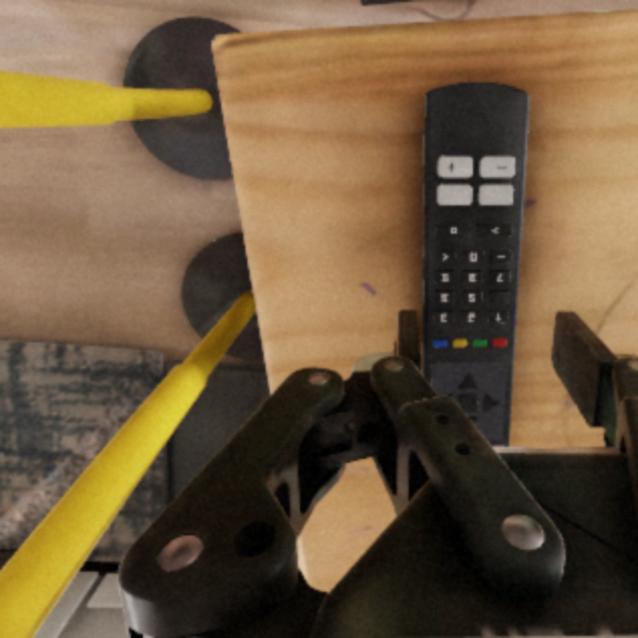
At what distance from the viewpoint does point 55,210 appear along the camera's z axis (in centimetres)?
126.6

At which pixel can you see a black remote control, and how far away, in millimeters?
(469, 178), 151 millimeters

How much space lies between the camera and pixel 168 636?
0.253 ft

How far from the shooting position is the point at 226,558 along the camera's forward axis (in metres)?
0.077

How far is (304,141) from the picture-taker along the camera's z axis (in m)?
0.171

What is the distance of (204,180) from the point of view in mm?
1165

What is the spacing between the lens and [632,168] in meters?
0.150

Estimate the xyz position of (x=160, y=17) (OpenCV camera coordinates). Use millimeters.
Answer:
(-338, -687, 1026)

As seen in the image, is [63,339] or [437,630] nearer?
[437,630]

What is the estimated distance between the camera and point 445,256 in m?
0.163

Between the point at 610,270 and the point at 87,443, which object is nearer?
the point at 610,270

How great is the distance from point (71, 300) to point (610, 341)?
139.0 cm

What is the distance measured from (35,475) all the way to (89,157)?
3.058 feet

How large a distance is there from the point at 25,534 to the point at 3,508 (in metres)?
0.103

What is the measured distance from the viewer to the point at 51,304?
1379 mm

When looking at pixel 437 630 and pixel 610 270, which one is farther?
pixel 610 270

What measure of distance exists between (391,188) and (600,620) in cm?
14.4

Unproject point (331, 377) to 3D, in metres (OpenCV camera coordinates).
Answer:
(0.005, 0.012, 0.118)
